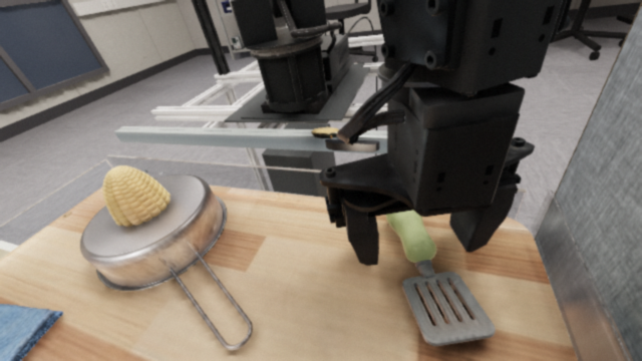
Which is nearer to us in this shot, the surface at [218, 106] or the yellow corn seen at [139, 204]?

the yellow corn seen at [139, 204]

The silver metal pan seen at [157, 246] is how far from the camera?

17.1 centimetres

Is the surface at [252, 347] more remote from the camera than the surface at [195, 147]? Write 1 for yes and 0 for no.

0

I want to know how far the surface at [516, 314] is from the camera.

13.4 centimetres

